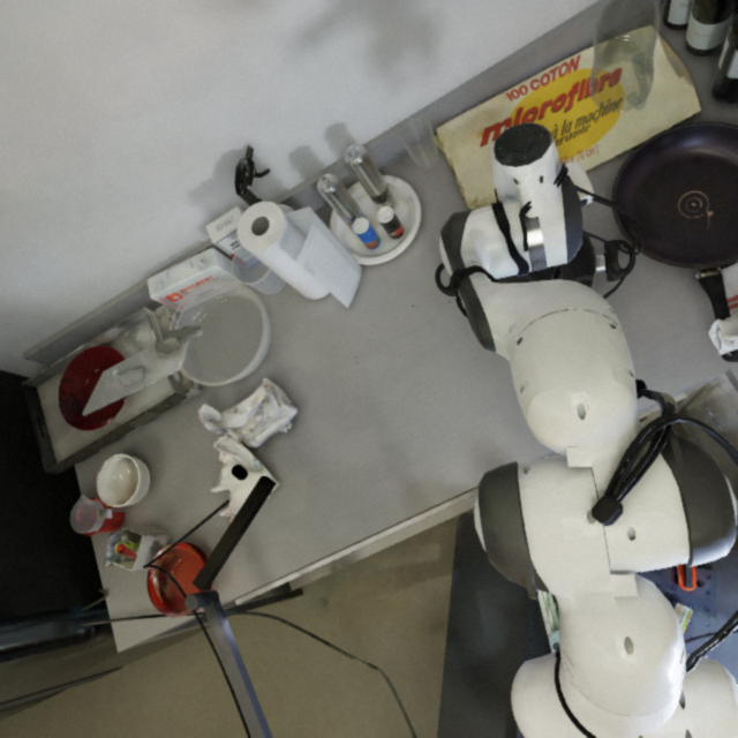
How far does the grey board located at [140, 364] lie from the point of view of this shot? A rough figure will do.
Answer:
1.5 metres
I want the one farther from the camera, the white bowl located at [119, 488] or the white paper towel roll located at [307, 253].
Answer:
The white bowl
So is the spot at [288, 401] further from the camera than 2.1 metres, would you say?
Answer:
No
